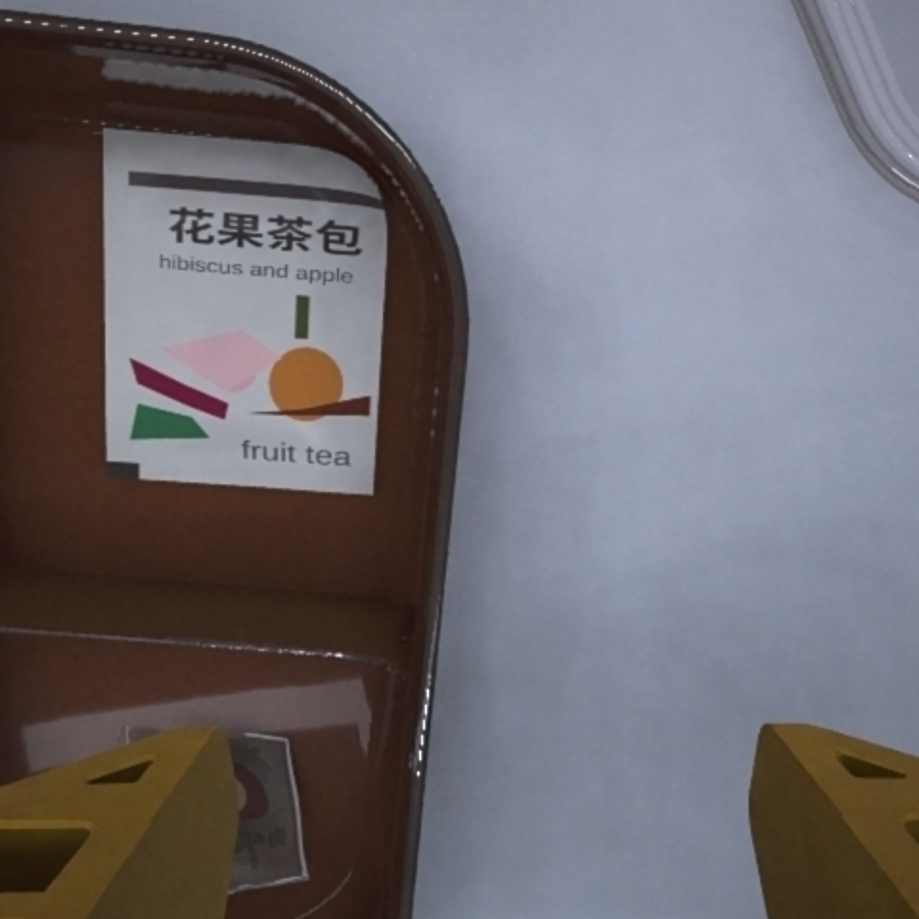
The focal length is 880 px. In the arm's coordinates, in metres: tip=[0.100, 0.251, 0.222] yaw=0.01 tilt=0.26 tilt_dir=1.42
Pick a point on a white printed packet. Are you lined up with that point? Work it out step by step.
White printed packet: pixel (286, 355)
Where the gripper would land: (459, 451)
Error right in the image ≈ -0.044 m
Error up in the image ≈ 0.028 m
Image right, in the arm's axes = (cos(yaw), sin(yaw)) = (cos(0.01), sin(0.01)) = (1.000, 0.010)
Image up, in the arm's axes = (-sin(yaw), cos(yaw)) = (-0.010, 1.000)
Move = error right × image right + error up × image up = -0.044 × (1.000, 0.010) + 0.028 × (-0.010, 1.000) = (-0.044, 0.028) m
Target = tip + move = (0.100, 0.251) + (-0.044, 0.028) = (0.056, 0.279) m
Distance to move = √((-0.044)² + 0.028²) = 0.052 m
Lined up (within 0.02 m)? 0.052 ≥ 0.02, so no
